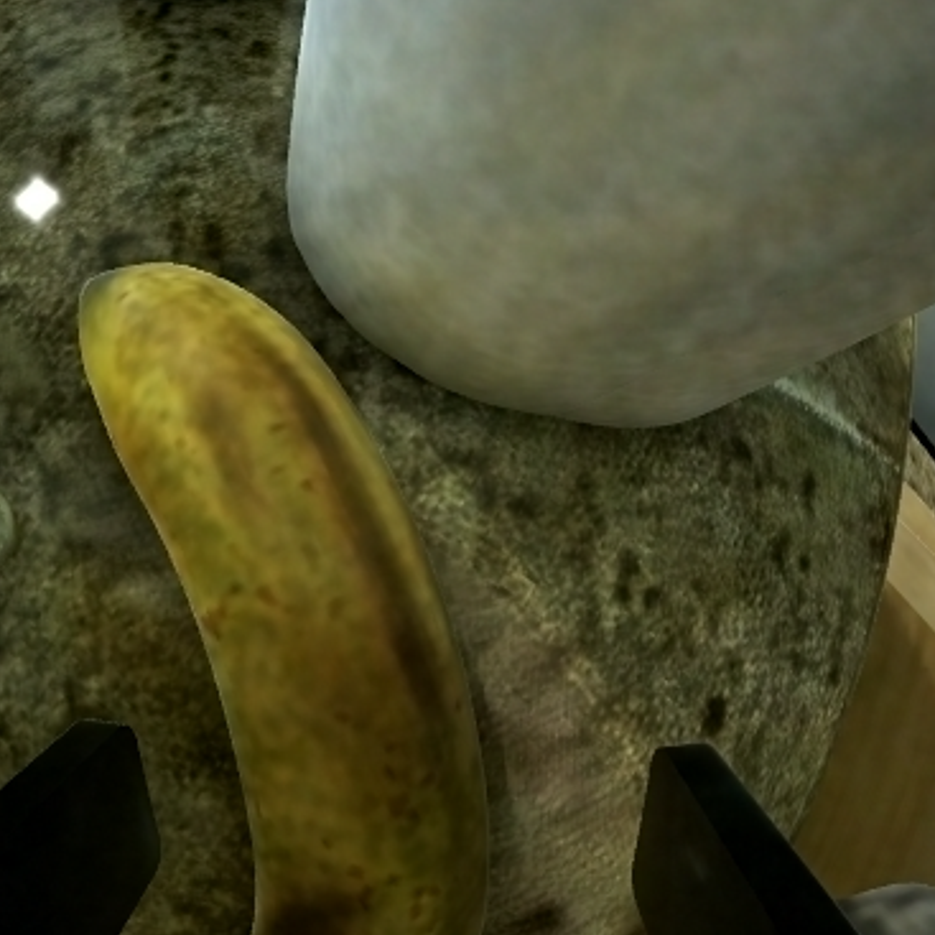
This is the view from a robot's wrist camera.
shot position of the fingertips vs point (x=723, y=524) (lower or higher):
Lower.
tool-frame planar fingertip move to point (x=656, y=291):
3.3 centimeters to the right, then 6.1 centimeters up.
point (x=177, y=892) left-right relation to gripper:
Left.
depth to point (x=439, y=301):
8.8 centimeters.
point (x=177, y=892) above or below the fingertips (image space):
Below.
